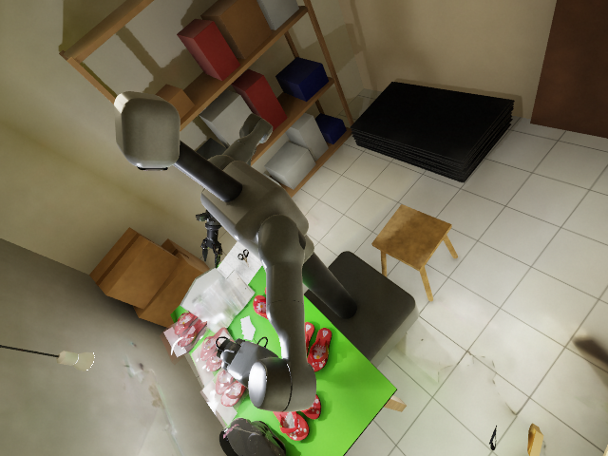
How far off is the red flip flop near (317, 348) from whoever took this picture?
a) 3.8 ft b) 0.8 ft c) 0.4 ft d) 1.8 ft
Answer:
a
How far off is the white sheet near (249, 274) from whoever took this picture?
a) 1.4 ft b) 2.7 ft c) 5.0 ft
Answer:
c
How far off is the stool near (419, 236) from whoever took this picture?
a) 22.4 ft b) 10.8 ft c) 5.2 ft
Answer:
c
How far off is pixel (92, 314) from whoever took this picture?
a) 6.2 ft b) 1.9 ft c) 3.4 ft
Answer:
a
